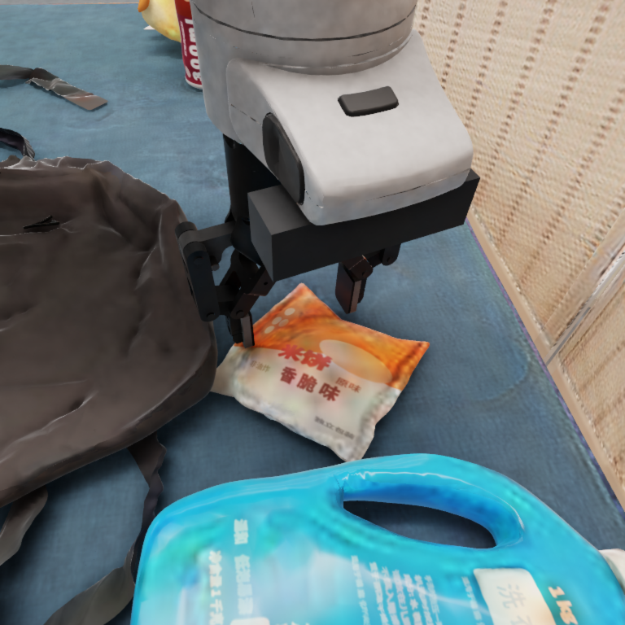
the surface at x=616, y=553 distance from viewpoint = 24.9cm
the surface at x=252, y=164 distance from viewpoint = 22.0cm
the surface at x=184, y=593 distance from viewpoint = 21.5cm
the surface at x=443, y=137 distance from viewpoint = 17.3cm
